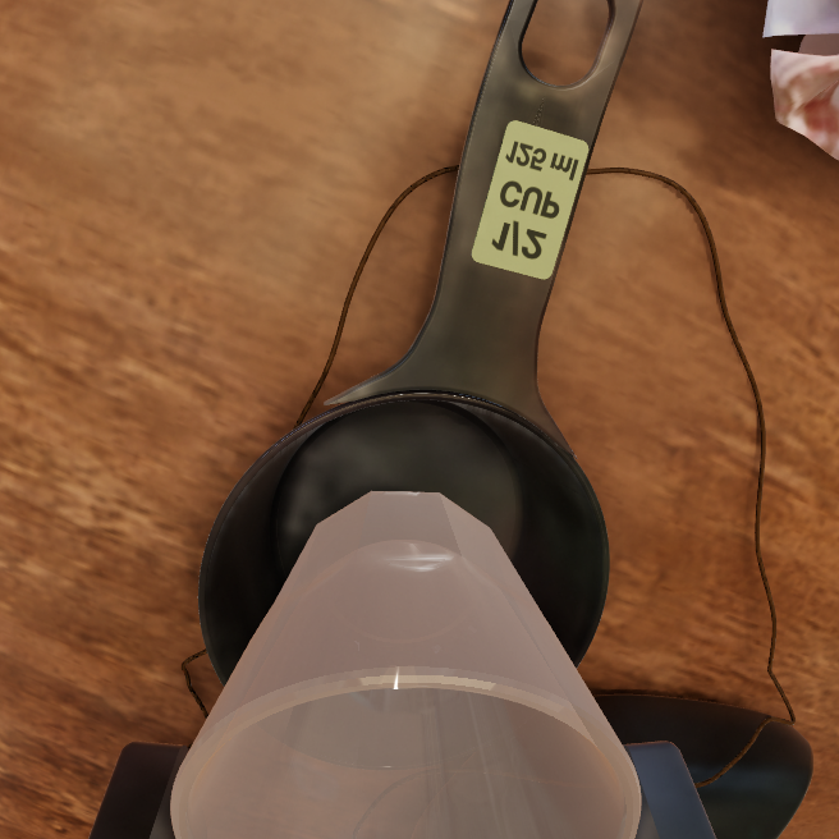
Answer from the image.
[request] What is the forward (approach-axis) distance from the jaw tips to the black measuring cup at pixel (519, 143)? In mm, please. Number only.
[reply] 54
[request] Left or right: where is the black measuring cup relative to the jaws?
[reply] right
